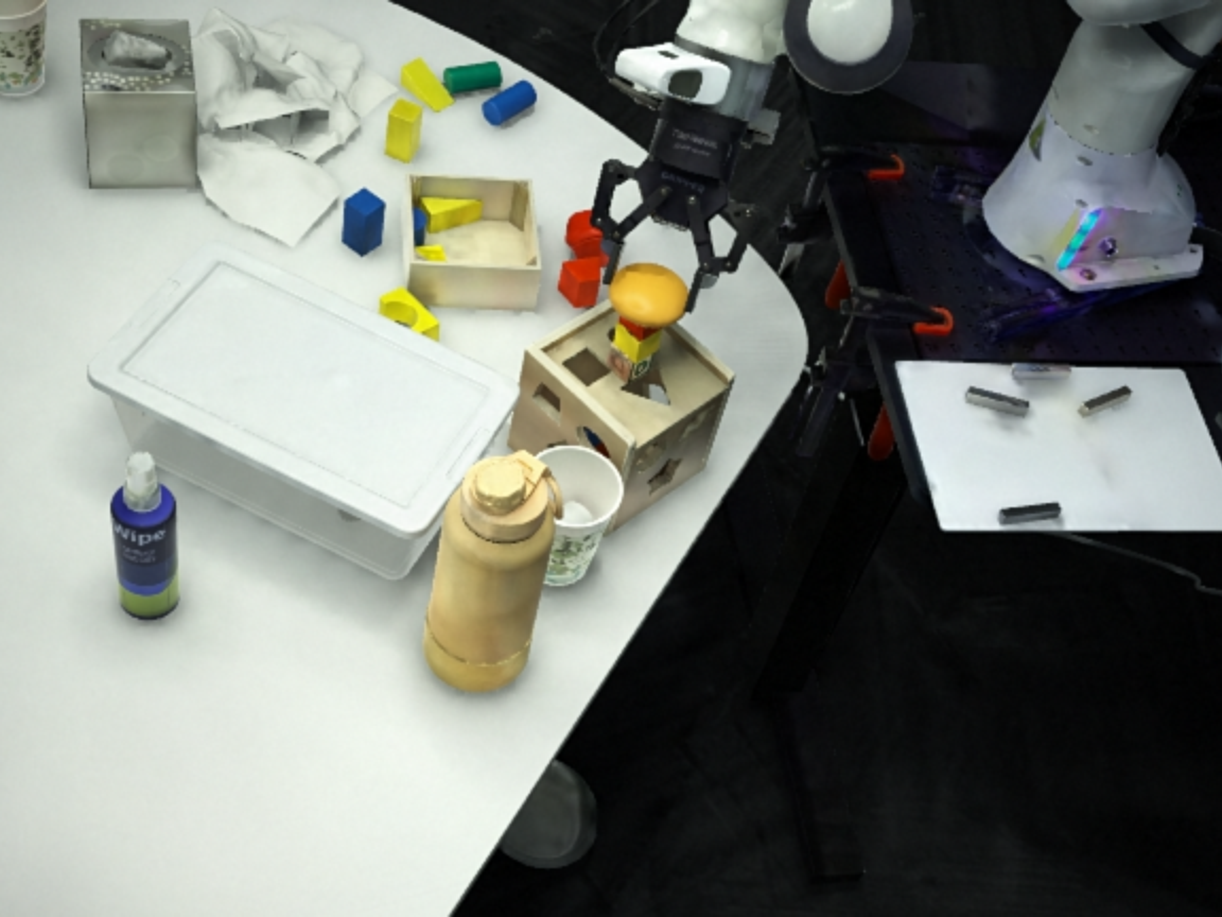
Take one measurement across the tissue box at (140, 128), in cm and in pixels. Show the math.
Actual span ≈ 16.9 cm
Edge pixels: (135, 19), (143, 188)
Span in pixels = √((143 − 135)² + (188 − 19)²) = 169 px
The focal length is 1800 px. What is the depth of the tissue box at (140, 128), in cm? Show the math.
Depth = focal length × actual span / span in pixels = 1800 × 16.9 / 169 = 180.0 cm
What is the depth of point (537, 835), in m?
2.254
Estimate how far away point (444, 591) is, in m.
1.472
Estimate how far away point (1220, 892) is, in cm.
239.5
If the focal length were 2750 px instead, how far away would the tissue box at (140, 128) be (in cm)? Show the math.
Depth = focal length × actual span / span in pixels = 2750 × 16.9 / 169 = 275.0 cm
